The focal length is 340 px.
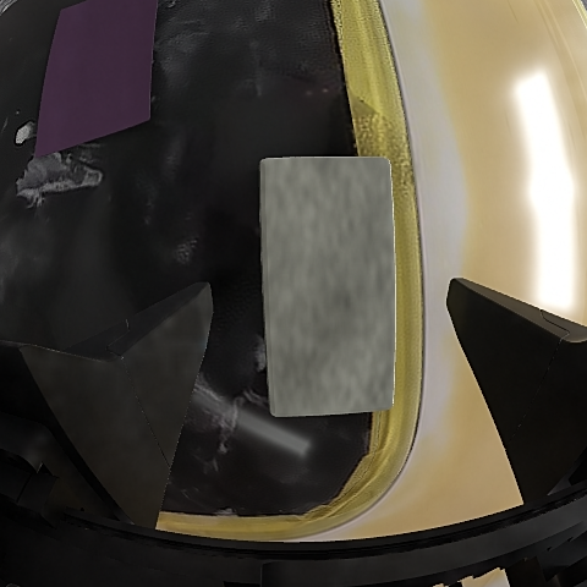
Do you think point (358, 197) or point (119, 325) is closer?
point (119, 325)

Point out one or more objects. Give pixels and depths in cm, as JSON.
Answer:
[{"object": "grey sanding block", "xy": [302, 234], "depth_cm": 12.6}, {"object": "purple sandpaper sheet", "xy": [104, 91], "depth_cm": 13.5}]

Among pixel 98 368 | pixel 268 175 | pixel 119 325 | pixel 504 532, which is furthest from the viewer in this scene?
pixel 268 175

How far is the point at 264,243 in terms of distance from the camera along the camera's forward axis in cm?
12.7

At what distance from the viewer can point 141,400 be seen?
64 mm

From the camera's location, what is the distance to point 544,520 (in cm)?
2.5

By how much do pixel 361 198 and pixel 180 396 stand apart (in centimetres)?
9.3

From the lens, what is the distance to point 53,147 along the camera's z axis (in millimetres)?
138

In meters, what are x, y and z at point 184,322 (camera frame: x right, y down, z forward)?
(-0.028, 0.008, 0.085)

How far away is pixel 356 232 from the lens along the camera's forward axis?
0.13 meters

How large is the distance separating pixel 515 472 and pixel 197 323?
0.10 meters

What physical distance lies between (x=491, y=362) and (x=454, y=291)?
0.093 ft

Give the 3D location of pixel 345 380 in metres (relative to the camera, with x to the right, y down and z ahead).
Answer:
(0.020, 0.035, 0.132)

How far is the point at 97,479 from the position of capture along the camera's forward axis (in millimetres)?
48

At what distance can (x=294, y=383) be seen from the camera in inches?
5.21

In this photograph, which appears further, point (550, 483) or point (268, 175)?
point (268, 175)

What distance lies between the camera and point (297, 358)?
131mm

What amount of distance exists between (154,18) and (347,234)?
151mm
